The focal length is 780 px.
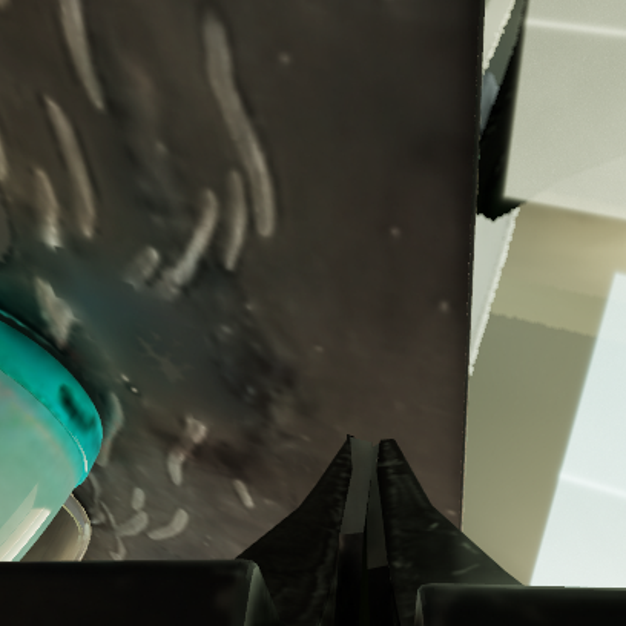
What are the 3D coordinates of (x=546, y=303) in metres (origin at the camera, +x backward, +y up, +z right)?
(-0.159, 0.002, 0.048)

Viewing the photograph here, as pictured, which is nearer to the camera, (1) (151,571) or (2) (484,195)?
(1) (151,571)

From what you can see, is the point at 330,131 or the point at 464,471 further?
the point at 464,471

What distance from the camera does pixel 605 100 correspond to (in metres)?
0.124

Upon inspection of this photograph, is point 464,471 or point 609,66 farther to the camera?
point 464,471

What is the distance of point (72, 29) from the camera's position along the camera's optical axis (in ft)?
0.534

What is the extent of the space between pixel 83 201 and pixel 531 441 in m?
0.129

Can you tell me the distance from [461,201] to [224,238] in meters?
0.063

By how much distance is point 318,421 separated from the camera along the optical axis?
0.232m

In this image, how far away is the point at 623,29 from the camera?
0.115m

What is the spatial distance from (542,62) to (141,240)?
0.117 meters

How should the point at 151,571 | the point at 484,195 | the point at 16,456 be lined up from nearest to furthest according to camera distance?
the point at 151,571 → the point at 484,195 → the point at 16,456

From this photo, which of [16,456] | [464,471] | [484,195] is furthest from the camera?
[16,456]

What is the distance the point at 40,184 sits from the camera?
0.205 meters

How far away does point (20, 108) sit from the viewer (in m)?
0.187

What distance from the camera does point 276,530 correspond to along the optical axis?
99 millimetres

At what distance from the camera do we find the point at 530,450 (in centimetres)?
19.6

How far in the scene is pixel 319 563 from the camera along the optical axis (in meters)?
0.088

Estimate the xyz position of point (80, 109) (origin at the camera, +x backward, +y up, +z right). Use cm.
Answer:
(-17.9, 4.7, -5.4)

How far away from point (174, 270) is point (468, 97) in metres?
0.100

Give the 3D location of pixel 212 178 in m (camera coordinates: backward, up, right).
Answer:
(-0.178, 0.031, -0.023)

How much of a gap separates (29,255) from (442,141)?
13.8 cm

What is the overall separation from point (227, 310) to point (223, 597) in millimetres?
179
